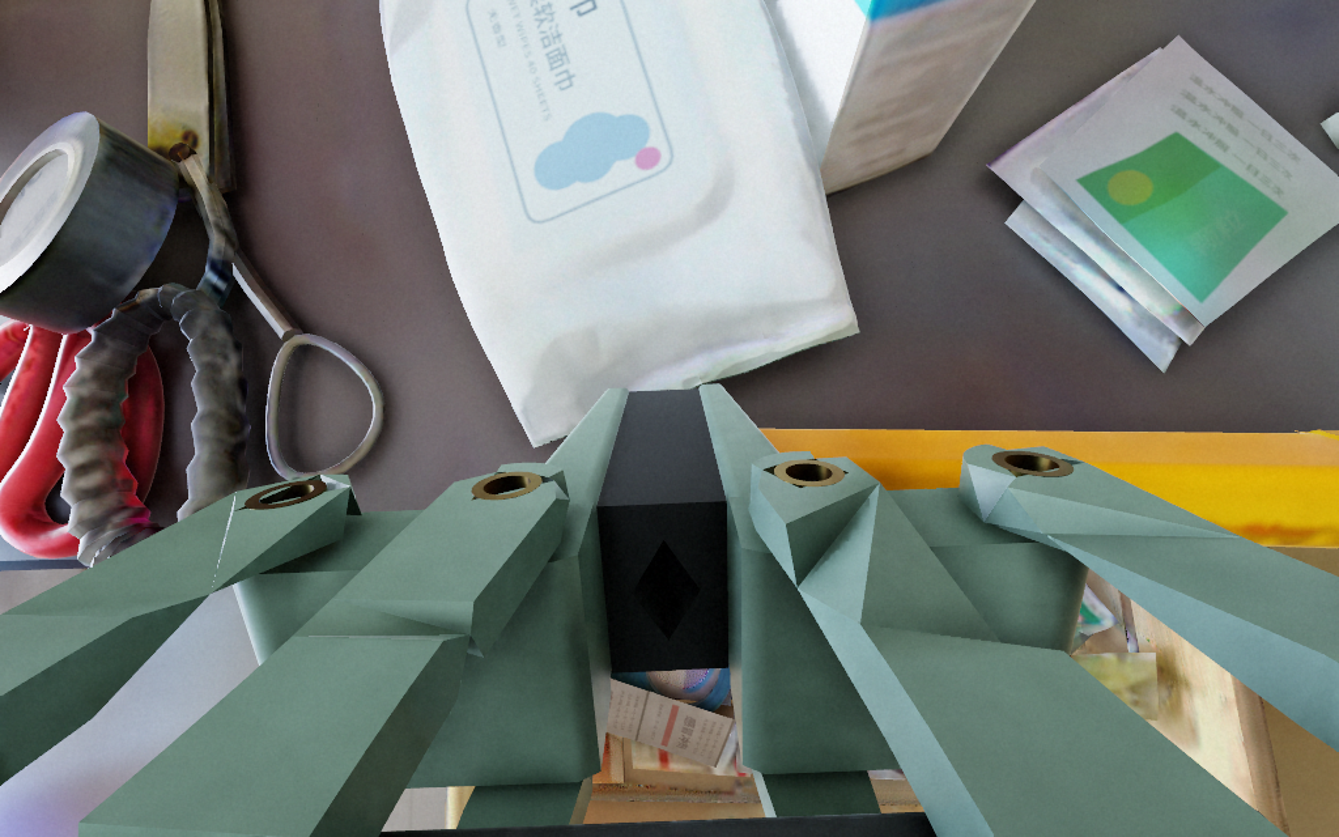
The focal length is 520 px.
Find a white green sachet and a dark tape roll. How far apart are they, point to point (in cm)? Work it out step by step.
White green sachet: at (1178, 175), depth ~ 13.7 cm
Dark tape roll: at (98, 233), depth ~ 14.5 cm
Difference across the image ~ 29.2 cm
Depth difference = 14.5 - 13.7 = 0.8 cm
Total distance = sqrt(difference across the image**2 + depth difference**2) = sqrt(29.2**2 + 0.8**2) = 29.2 cm
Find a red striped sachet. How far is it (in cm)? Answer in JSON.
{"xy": [649, 753], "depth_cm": 42.3}
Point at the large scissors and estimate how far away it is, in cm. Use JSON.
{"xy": [205, 101], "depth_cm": 18.3}
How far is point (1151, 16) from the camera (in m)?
0.16
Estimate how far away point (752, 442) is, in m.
0.07
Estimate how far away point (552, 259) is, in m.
0.13
